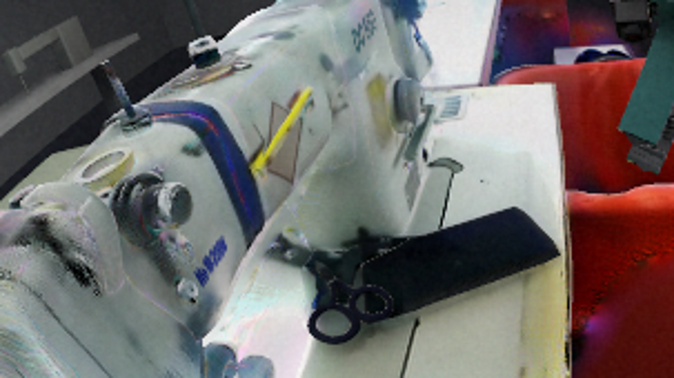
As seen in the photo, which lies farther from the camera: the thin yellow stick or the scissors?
scissors
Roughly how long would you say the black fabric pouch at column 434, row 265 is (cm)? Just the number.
16.0
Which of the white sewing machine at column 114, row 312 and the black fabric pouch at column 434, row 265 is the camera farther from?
black fabric pouch
